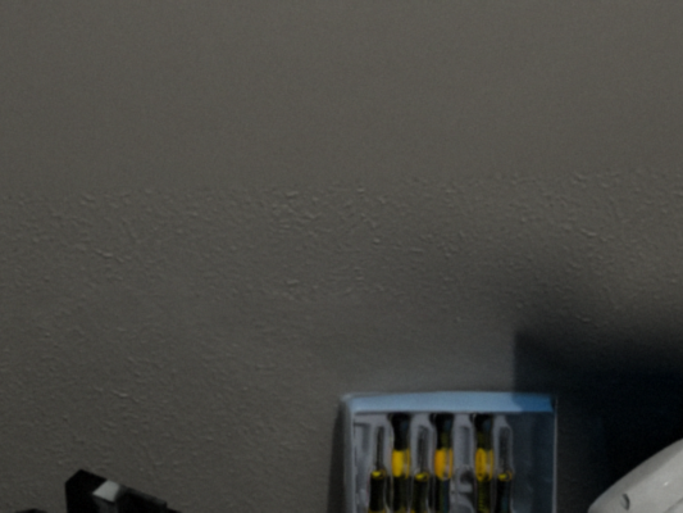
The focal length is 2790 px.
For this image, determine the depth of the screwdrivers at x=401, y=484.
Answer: 2.42 meters
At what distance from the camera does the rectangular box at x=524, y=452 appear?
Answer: 2.40 meters
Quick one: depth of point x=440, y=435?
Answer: 2.39 meters
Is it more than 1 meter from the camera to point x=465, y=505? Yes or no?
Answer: yes
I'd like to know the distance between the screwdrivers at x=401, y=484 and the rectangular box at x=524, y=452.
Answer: 0.11 meters
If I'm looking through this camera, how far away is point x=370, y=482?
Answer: 2.42 meters
